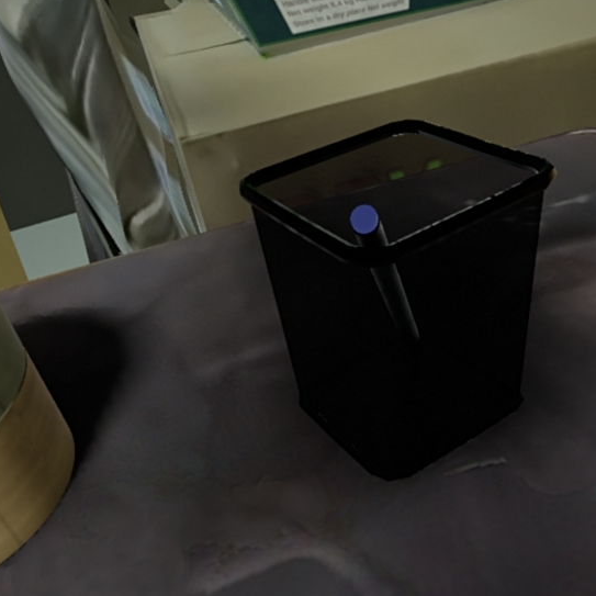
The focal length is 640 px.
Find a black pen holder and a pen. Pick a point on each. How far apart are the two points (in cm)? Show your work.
Black pen holder: at (377, 367), depth ≈ 19.9 cm
Pen: at (363, 232), depth ≈ 16.3 cm
Offset across the image ≈ 3.4 cm
Depth offset = 19.9 - 16.3 = 3.6 cm
Total distance = √(offset across the image² + depth offset²) = √(3.4² + 3.6²) = 5.0 cm
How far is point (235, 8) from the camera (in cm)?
47.1
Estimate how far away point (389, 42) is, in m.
0.489
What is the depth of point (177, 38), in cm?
57.7
